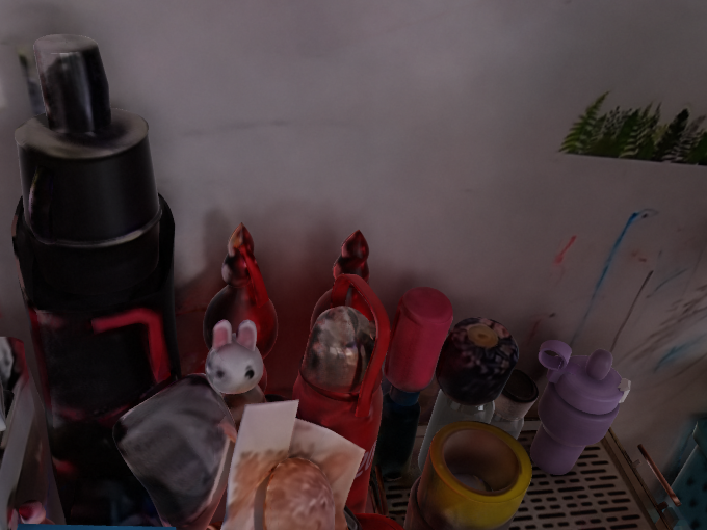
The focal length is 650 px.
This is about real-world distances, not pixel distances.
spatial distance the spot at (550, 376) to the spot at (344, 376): 35.5 centimetres
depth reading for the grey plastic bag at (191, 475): 54.1 centimetres
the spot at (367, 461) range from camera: 64.7 centimetres
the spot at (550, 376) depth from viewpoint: 81.6 centimetres
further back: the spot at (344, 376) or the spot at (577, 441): the spot at (577, 441)
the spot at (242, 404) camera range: 58.1 centimetres
